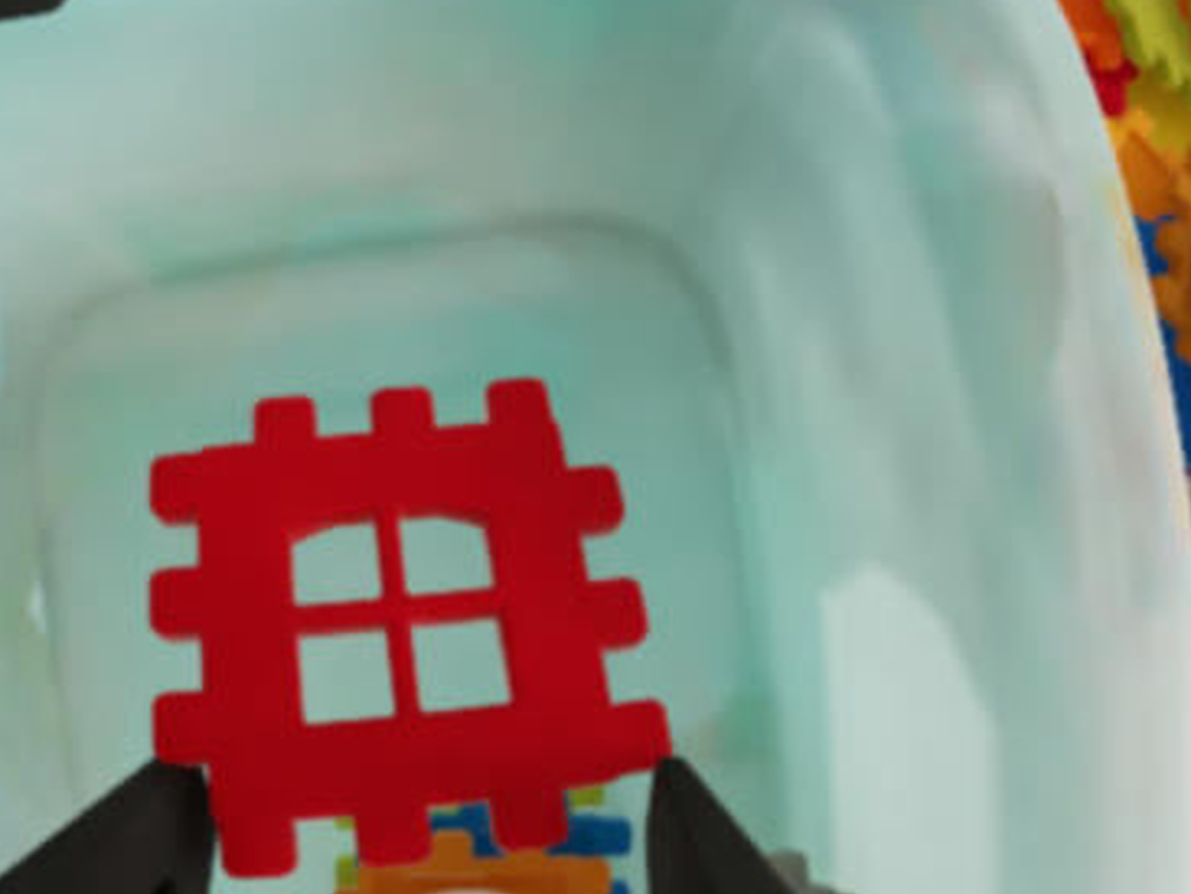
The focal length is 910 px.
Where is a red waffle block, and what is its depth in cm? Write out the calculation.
Pixel: (262, 513)
Opposite edges: (199, 643), (645, 606)
Size in pixels = √((645 − 199)² + (643 − 606)²) = 448 px
Real size ≈ 4.9 cm
Distance from the camera = focal length × real size / size in pixels = 910 × 4.9 / 448 = 10.0 cm
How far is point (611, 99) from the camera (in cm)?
14.0
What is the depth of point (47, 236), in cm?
15.7
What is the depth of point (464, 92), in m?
0.13
